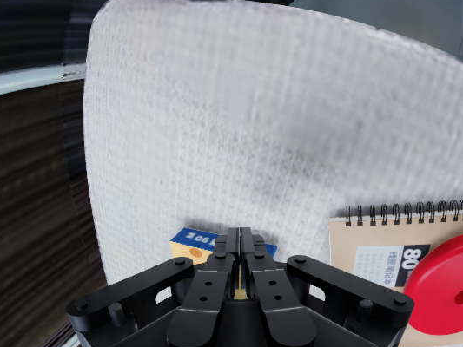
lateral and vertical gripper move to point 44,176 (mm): 358 to the left, 4 up
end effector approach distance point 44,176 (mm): 242
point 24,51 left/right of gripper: left
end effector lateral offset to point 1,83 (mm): 357 to the left
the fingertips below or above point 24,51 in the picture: below
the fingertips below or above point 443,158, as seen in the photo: below
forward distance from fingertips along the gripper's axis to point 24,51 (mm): 122
